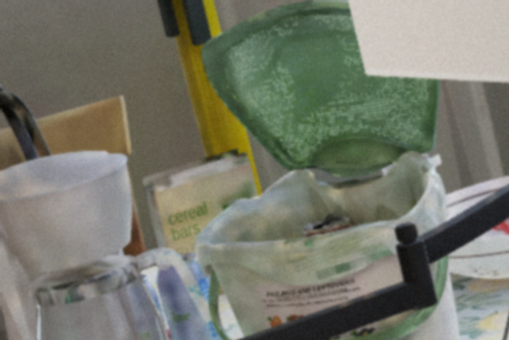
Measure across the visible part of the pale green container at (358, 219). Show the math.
True size ≈ 28.3 cm
Edge pixels: (197, 244), (446, 206)
Size in the image = √((446 − 197)² + (244 − 206)²) = 252 px
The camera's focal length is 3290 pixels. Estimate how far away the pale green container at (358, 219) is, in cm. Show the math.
Distance from the camera = focal length × true size ÷ size in the image = 3290 × 28.3 ÷ 252 = 369.5 cm
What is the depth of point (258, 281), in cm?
357.2
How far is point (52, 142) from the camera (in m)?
4.866
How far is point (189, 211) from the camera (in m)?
4.257
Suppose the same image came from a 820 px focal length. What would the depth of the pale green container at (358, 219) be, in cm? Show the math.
Distance from the camera = focal length × true size ÷ size in the image = 820 × 28.3 ÷ 252 = 92.1 cm
